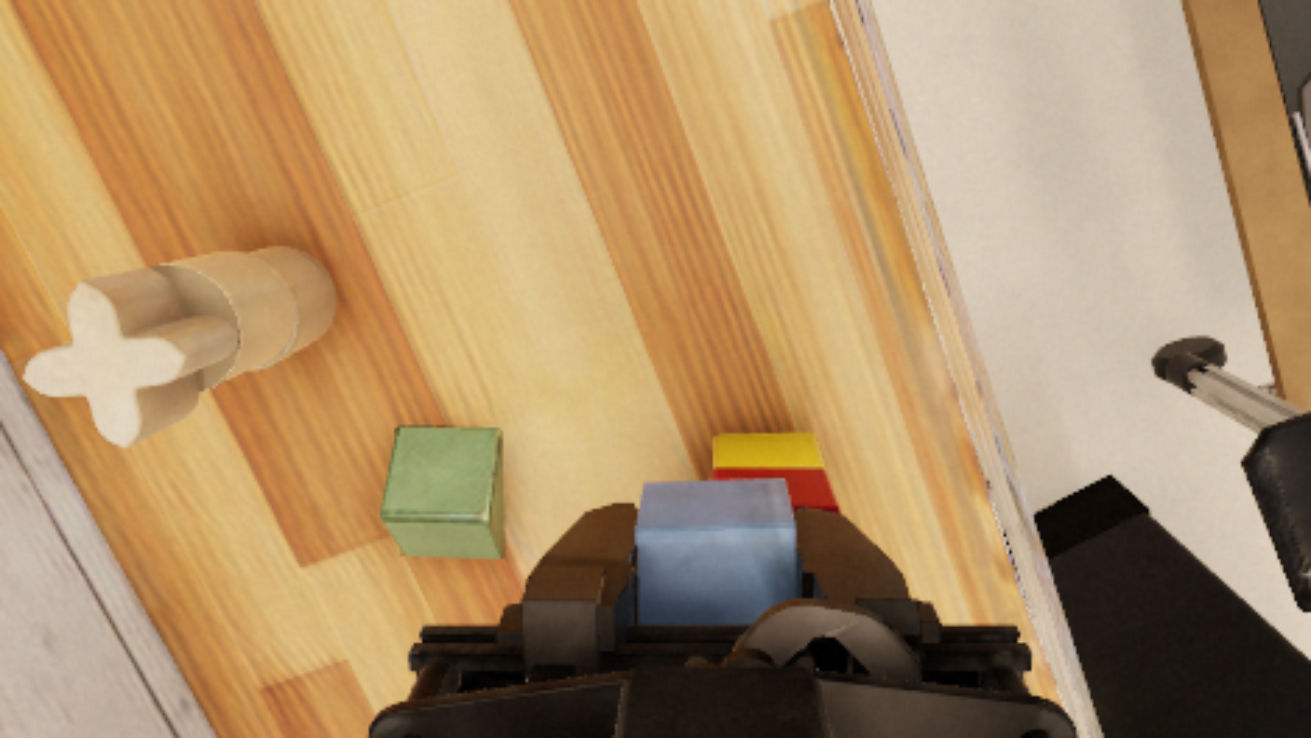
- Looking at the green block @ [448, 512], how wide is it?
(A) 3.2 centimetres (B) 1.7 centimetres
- (A) 3.2 centimetres
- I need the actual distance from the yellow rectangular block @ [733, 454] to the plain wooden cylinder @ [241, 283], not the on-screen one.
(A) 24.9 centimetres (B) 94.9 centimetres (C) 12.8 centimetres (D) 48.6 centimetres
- (C) 12.8 centimetres
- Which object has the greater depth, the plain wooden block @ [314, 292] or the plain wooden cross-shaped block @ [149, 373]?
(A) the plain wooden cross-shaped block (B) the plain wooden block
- (B) the plain wooden block
